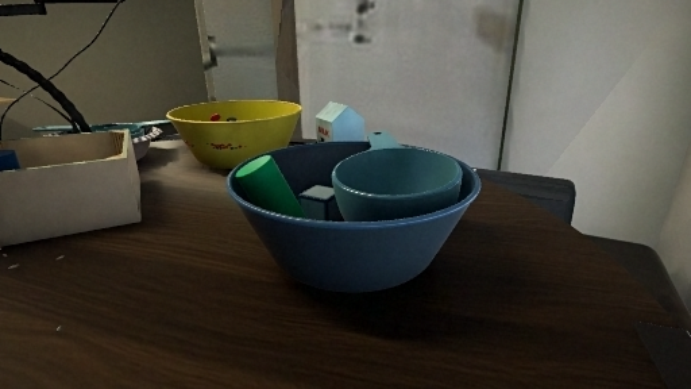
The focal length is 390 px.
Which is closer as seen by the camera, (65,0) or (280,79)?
(65,0)

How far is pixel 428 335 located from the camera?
218mm

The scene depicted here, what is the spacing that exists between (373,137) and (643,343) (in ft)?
0.787

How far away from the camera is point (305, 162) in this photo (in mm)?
348

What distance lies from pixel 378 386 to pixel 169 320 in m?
0.130

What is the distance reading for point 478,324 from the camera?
22.6cm

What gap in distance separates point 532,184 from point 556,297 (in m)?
1.163

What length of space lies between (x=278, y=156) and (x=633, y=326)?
0.891 ft

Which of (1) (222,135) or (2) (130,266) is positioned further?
(1) (222,135)

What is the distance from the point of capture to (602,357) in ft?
0.665

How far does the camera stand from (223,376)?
0.632ft

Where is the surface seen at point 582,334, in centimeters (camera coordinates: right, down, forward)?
(13.3, 7.9, 21.8)

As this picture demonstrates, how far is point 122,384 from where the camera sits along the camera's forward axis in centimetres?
18.8

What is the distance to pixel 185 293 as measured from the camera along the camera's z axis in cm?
25.5

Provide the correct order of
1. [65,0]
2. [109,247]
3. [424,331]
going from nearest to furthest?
[424,331]
[109,247]
[65,0]

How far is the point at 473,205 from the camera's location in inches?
15.23

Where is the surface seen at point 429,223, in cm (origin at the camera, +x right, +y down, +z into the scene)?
(4.6, 1.6, 21.3)
